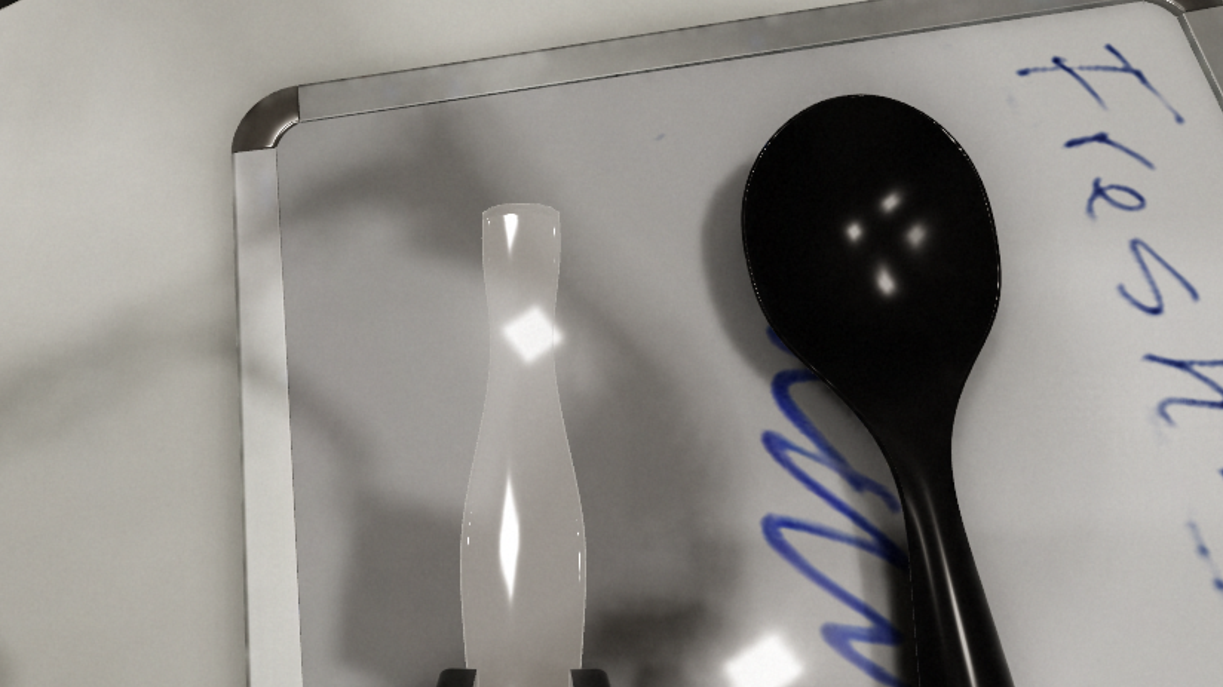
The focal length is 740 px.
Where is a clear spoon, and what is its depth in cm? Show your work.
Location: (523, 491)
Edge pixels: (460, 573), (585, 573)
Apparent size = 585 − 460 = 125 px
True size ≈ 2.5 cm
Distance = focal length × true size / apparent size = 740 × 2.5 / 125 = 14.8 cm
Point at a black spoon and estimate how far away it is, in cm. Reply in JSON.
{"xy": [854, 177], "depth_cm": 18.4}
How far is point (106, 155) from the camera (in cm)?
22.3
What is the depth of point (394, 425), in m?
0.184
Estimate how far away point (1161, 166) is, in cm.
19.7
